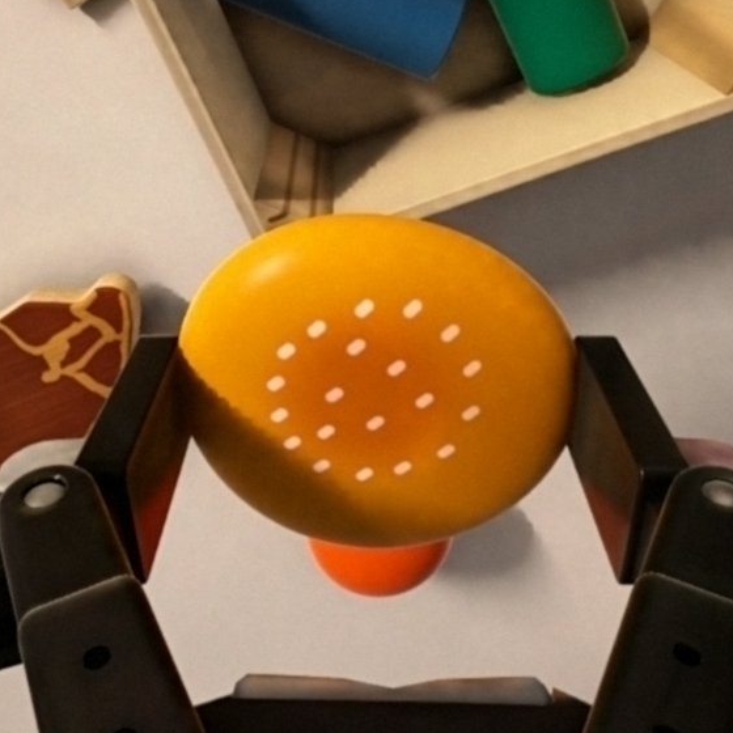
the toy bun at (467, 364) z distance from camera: 12 cm
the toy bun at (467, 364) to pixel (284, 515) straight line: 5 cm
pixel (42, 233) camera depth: 25 cm
